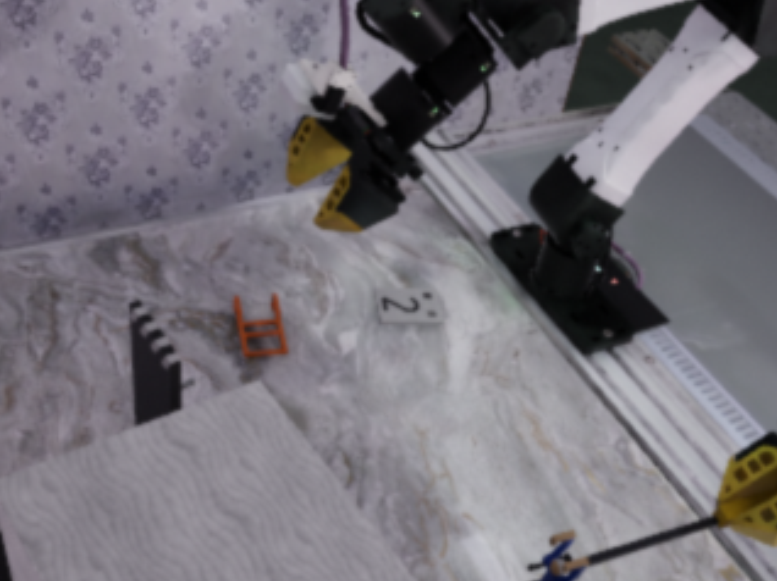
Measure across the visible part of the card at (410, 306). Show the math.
Physical span ≈ 6.7 cm
Opposite edges: (376, 306), (439, 306)
Span in the image = 439 − 376 = 63 px
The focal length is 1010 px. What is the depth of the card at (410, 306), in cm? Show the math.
Distance = focal length × physical span / span in the image = 1010 × 6.7 / 63 = 107.4 cm
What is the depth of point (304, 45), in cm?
113.1
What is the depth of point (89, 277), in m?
1.018
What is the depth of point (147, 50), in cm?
103.8
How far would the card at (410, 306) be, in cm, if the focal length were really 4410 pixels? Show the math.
Distance = focal length × physical span / span in the image = 4410 × 6.7 / 63 = 469.0 cm
